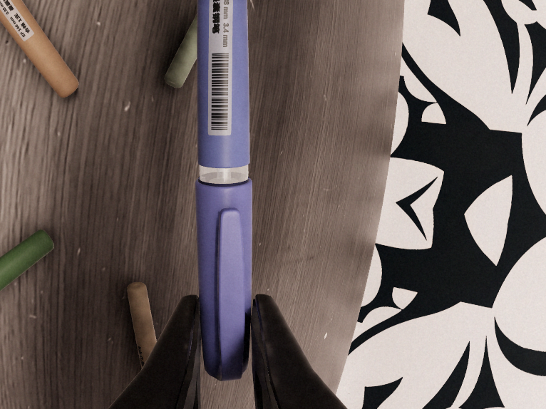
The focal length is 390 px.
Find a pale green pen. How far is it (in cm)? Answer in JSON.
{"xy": [173, 79], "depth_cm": 18.2}
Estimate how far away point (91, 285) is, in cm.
16.8
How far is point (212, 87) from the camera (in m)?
0.08
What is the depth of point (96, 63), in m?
0.16
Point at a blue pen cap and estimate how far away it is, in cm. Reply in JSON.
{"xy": [214, 209], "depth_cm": 8.3}
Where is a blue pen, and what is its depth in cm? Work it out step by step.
Location: (230, 164)
Opposite edges: (196, 79), (248, 79)
Size in the image = 248 - 196 = 52 px
Physical size ~ 1.1 cm
Depth = focal length * physical size / size in the image = 390 * 1.1 / 52 = 8.3 cm
